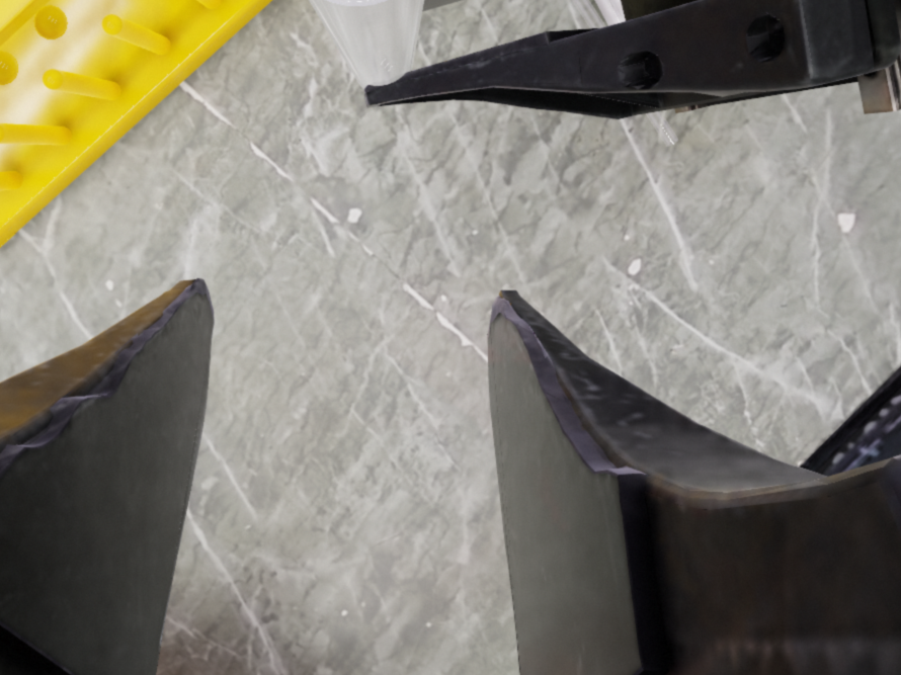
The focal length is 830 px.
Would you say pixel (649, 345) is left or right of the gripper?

right

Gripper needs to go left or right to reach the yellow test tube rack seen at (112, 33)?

For the yellow test tube rack, it's left.

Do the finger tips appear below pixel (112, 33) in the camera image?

Yes.

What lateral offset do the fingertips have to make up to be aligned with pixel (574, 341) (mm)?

Probably 95 mm right.

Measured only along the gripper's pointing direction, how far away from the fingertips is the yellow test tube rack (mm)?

I'd say 179 mm.

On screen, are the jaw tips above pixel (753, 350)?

Yes.

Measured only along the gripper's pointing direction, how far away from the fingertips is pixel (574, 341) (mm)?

About 136 mm along the axis.

